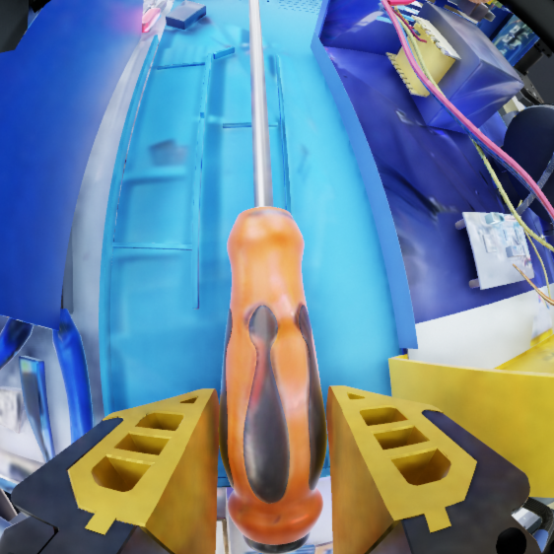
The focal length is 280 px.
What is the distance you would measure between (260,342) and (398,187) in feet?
0.371

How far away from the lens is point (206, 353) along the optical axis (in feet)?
0.366

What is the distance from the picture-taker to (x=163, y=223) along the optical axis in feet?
0.391

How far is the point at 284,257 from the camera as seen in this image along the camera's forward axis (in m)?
0.079

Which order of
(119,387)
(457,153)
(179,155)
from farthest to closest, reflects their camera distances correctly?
1. (457,153)
2. (179,155)
3. (119,387)

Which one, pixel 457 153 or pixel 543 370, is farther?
pixel 457 153

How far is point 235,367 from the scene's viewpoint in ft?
0.237

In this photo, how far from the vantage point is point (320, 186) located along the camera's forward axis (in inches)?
5.34

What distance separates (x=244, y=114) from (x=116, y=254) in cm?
10.0

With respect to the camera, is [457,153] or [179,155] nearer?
[179,155]

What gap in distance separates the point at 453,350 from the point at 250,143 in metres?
0.147

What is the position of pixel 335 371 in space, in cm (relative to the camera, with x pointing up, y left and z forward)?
(-4.2, -2.6, 11.9)

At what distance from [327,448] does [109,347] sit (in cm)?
10.7

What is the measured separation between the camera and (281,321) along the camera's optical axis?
0.073m

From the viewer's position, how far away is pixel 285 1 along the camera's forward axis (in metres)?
0.177

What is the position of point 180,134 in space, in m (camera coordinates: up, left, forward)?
(0.076, 0.050, 0.130)

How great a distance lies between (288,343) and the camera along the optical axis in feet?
0.236
